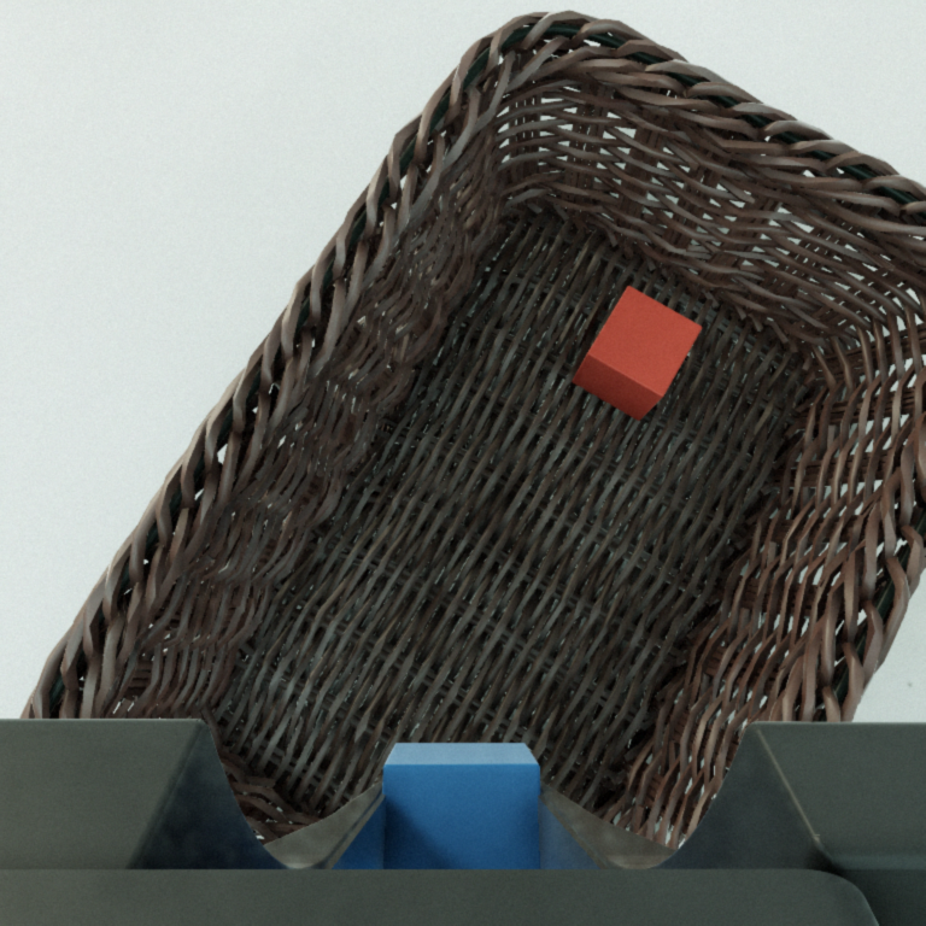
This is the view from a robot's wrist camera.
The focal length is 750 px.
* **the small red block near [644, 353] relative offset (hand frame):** Right: 2 inches, up: 2 inches, forward: 5 inches.
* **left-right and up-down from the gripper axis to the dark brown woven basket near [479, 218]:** Right: 0 inches, up: 3 inches.
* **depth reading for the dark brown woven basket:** 11 inches.
